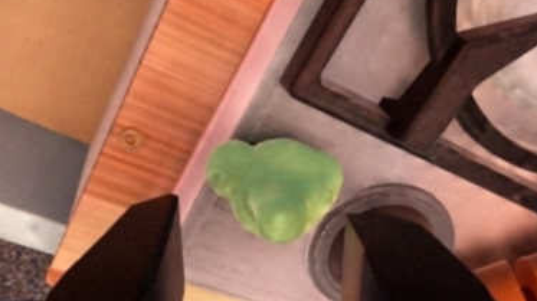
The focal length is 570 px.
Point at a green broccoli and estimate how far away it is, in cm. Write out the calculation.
Location: (264, 185)
Edge pixels: (205, 163), (329, 207)
Size in pixels = √((329 - 205)² + (207 - 163)²) = 132 px
Real size ≈ 3.3 cm
Distance from the camera = focal length × real size / size in pixels = 570 × 3.3 / 132 = 14.2 cm
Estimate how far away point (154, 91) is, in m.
0.163
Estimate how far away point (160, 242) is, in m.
0.094
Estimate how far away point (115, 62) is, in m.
0.233
